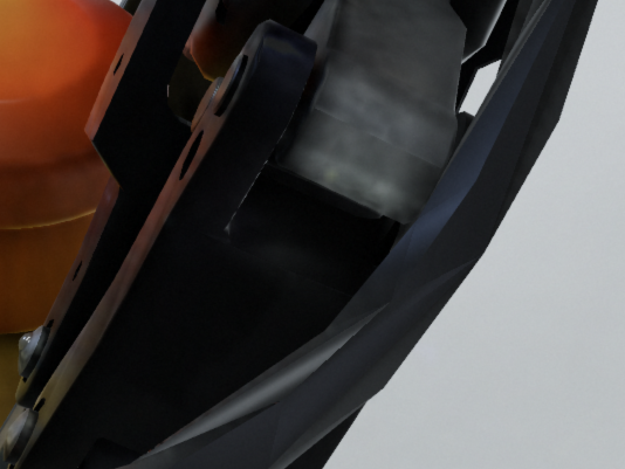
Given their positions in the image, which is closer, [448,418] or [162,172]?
[162,172]

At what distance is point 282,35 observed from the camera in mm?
273

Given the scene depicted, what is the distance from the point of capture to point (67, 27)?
1.157ft

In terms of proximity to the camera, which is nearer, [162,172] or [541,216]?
[162,172]

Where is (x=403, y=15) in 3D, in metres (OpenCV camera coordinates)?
(0.008, -0.020, 0.287)

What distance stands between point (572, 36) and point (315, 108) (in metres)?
0.037

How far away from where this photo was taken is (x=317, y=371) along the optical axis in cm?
22.9

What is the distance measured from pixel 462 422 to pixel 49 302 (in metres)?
0.264

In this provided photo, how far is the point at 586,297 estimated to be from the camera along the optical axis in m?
0.654

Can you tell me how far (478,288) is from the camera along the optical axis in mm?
654

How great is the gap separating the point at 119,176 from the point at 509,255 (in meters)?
0.354

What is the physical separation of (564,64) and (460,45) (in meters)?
0.049

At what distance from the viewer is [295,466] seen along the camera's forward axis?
0.295 meters

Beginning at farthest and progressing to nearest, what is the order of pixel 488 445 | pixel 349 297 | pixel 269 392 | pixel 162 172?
pixel 488 445
pixel 162 172
pixel 349 297
pixel 269 392

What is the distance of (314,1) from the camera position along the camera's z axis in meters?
0.313

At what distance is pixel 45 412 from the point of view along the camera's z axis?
30.0 centimetres

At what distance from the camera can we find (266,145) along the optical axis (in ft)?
0.895

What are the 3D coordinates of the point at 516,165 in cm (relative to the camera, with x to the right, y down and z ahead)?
(1.5, -0.5, 23.8)

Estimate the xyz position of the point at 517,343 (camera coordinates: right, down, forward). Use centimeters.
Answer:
(4.1, 2.2, 64.1)

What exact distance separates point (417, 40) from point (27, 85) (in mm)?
71

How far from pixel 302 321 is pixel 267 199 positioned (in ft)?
0.038

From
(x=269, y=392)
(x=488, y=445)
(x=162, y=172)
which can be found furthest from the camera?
(x=488, y=445)

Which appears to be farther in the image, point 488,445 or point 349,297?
point 488,445
